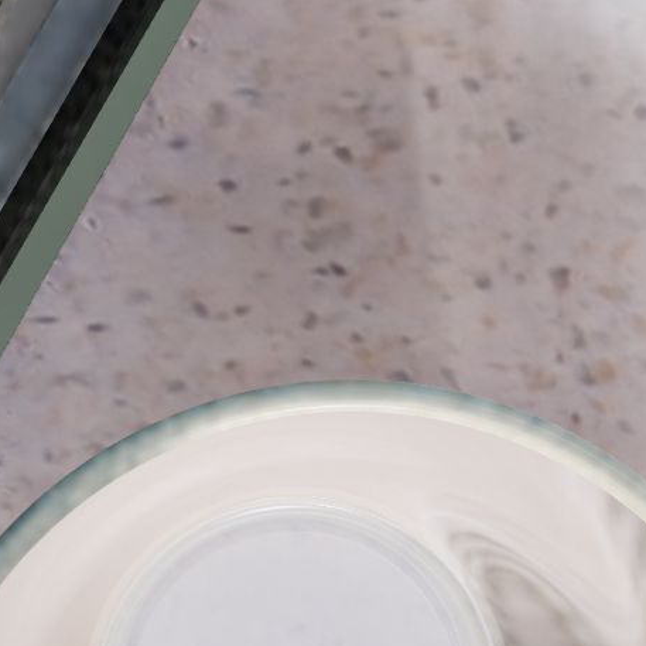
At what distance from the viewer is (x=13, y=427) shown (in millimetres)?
176

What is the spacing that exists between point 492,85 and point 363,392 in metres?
0.10

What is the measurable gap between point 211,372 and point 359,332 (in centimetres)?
2.1

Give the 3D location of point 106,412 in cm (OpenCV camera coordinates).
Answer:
(-3.0, 1.2, 17.8)

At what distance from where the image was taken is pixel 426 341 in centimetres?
18.2

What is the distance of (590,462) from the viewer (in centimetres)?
10.2

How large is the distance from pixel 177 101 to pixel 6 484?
58 millimetres

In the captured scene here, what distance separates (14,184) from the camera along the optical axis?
0.23 meters

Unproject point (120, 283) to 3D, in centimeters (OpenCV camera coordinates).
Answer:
(-2.8, -0.5, 18.0)

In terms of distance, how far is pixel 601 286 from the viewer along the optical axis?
7.29 inches

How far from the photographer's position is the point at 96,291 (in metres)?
0.18

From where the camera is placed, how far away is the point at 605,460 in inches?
4.02

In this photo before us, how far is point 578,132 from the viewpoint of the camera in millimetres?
188

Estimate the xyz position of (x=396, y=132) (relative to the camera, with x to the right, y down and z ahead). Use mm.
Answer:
(10, -26, 185)

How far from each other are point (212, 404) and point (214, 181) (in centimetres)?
8.6

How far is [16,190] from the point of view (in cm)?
23.3
